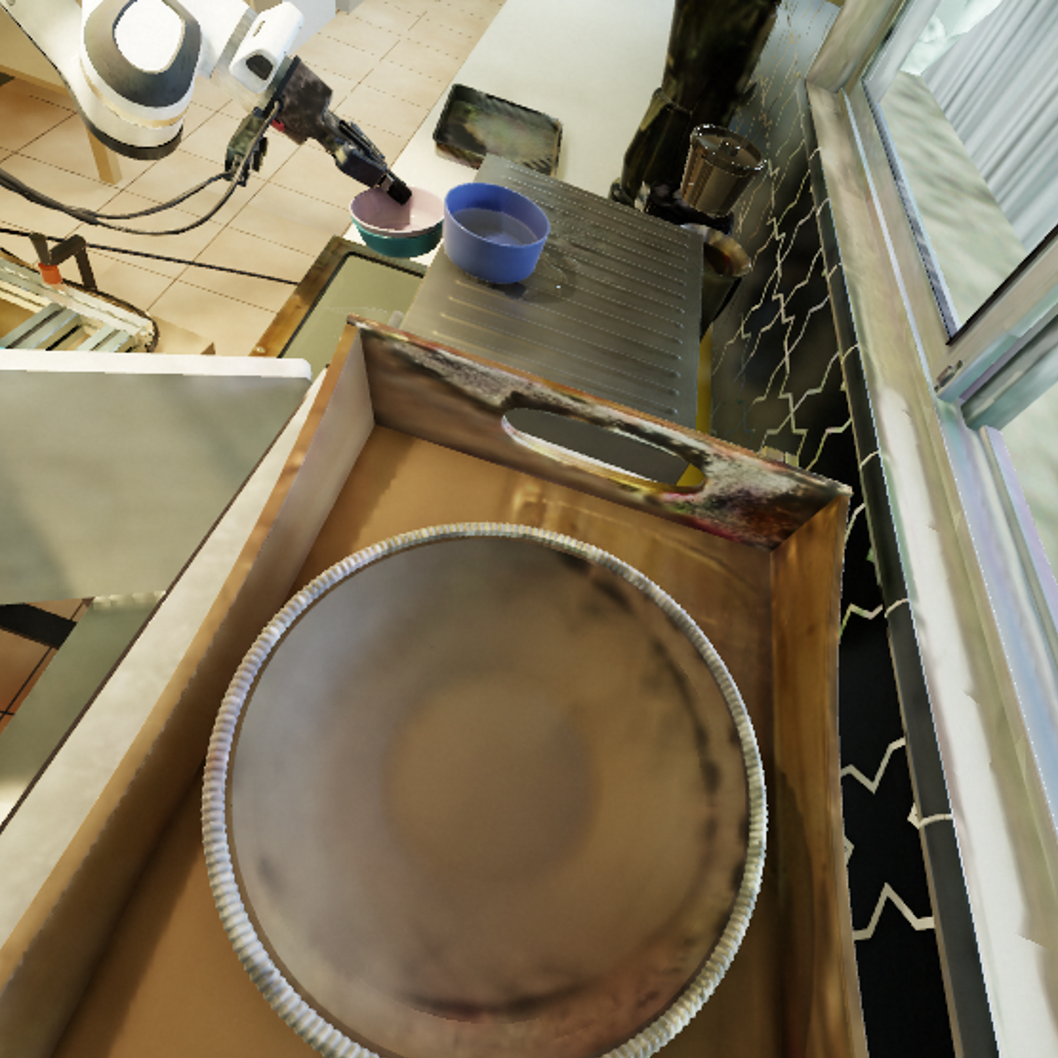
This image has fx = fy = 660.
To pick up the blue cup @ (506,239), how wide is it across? 9.9 centimeters
